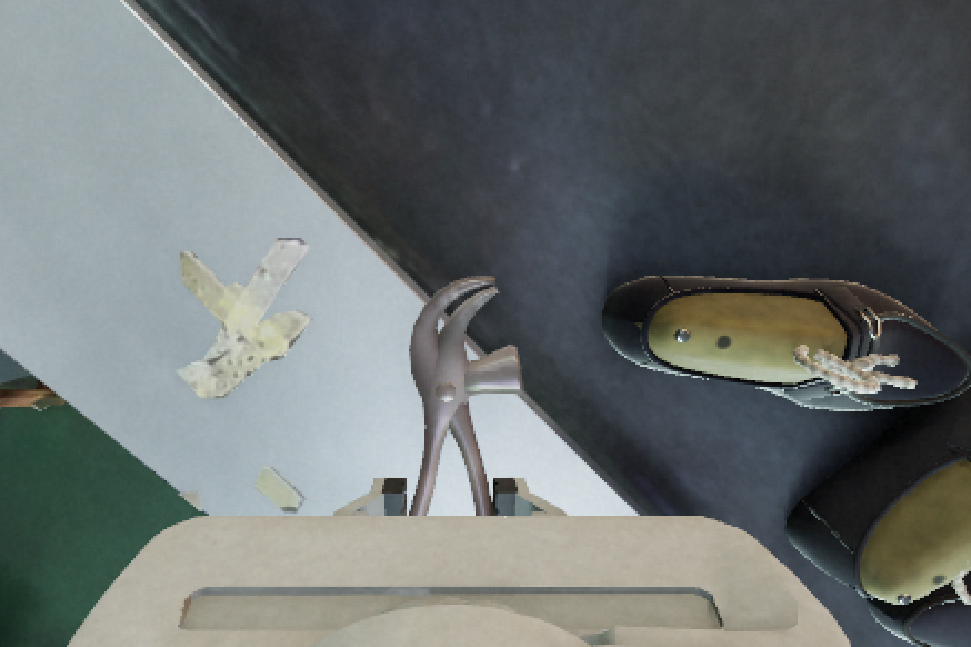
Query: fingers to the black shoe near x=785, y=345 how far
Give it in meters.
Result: Approx. 0.196 m.
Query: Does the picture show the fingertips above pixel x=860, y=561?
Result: Yep.
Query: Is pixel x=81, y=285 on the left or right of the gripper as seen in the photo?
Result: Left.
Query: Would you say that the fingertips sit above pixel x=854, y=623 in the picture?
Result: Yep.
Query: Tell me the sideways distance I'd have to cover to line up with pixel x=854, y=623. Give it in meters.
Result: Right by 0.351 m.
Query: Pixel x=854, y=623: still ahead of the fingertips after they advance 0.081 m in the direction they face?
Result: Yep.
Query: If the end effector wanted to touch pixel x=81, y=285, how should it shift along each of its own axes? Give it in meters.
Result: Left by 0.232 m; up by 0.088 m; forward by 0.101 m.
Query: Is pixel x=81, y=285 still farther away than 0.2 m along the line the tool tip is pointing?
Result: Nope.
